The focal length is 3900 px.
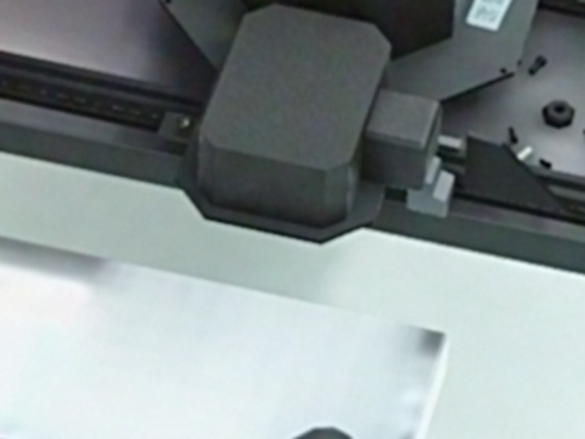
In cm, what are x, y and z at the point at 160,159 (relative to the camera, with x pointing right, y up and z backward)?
(-7.3, 3.3, -215.1)

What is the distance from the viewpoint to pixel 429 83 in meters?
2.15

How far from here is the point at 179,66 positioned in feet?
7.20

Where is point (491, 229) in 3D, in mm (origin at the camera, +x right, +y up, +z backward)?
(108, -6, -2124)

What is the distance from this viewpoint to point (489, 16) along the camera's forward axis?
7.173 feet

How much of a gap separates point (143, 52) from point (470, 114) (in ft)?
0.62

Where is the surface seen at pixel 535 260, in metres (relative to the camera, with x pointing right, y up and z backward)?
(0.133, -0.023, -2.132)

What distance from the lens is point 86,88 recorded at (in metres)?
2.15

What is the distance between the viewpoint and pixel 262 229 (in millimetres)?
2069

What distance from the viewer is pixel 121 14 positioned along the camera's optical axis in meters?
2.22

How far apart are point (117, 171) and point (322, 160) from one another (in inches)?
6.66

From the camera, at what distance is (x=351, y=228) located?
81.53 inches

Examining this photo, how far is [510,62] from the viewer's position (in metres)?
2.16

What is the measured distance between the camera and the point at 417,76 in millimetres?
2152
